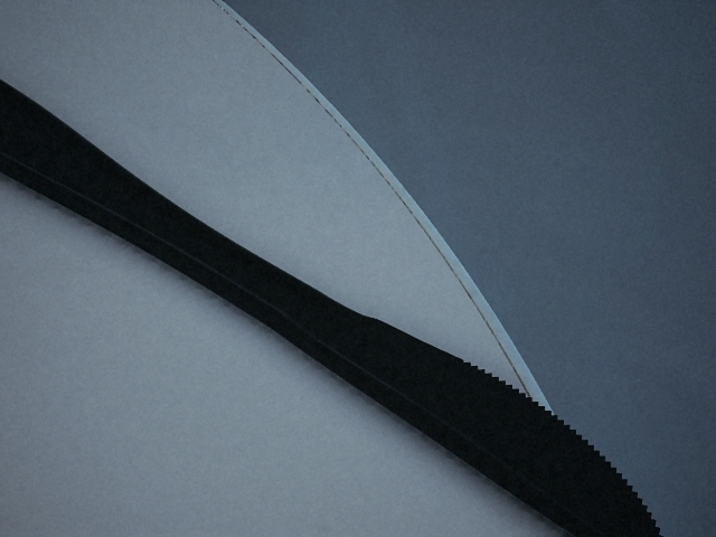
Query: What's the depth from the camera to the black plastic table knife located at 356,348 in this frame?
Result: The depth of the black plastic table knife located at 356,348 is 0.378 m.
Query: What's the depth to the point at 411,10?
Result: The point at 411,10 has a depth from the camera of 0.787 m.
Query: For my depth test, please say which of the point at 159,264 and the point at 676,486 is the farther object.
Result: In terms of distance to the camera, between the point at 159,264 and the point at 676,486 the larger belongs to the point at 676,486.
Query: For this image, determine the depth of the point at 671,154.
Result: Looking through the camera, the point at 671,154 is about 0.739 m away.
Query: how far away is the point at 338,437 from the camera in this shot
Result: The range from the camera to the point at 338,437 is 0.366 m.
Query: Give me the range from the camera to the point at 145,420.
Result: The camera sees the point at 145,420 at a depth of 0.368 m.
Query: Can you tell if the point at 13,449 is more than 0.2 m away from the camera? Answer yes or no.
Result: Yes.
